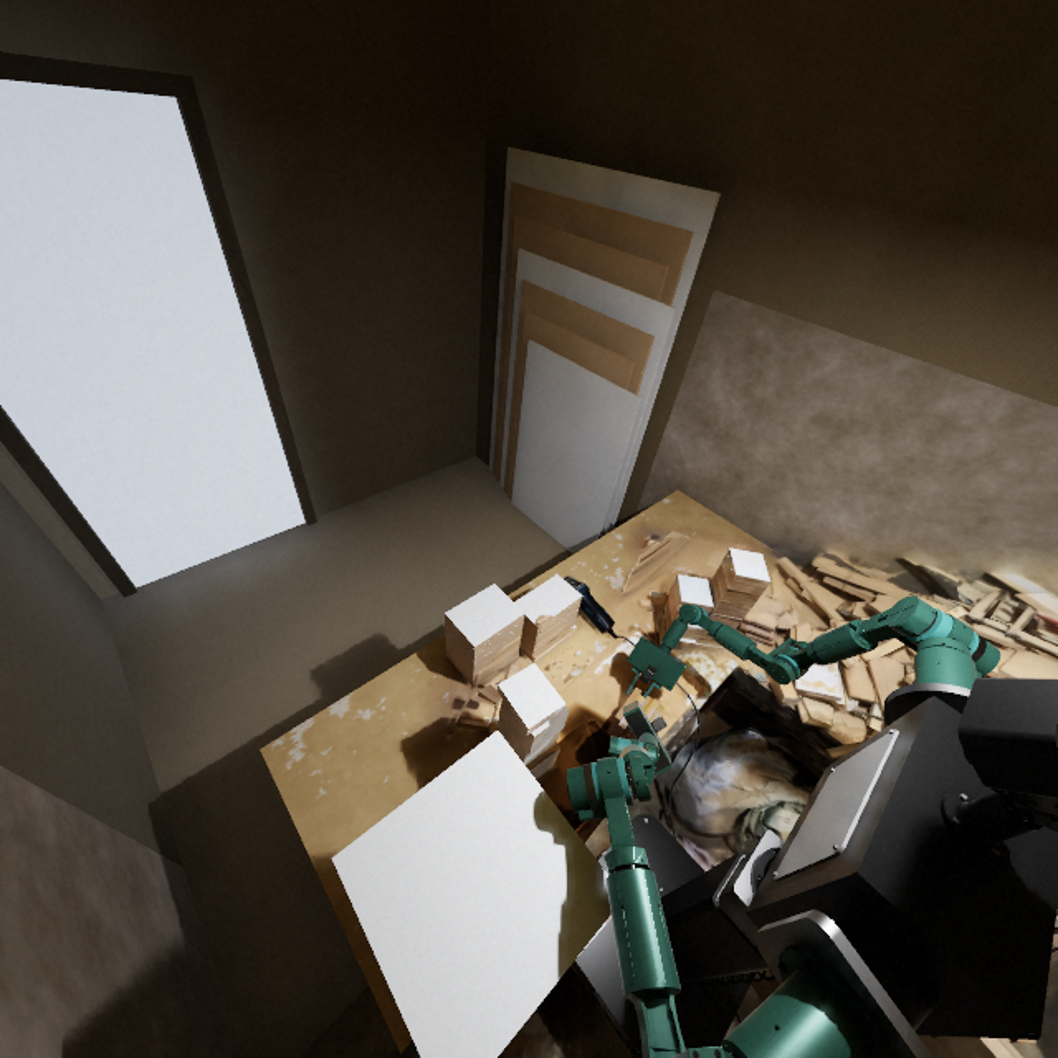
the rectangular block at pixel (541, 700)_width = 11 centimeters
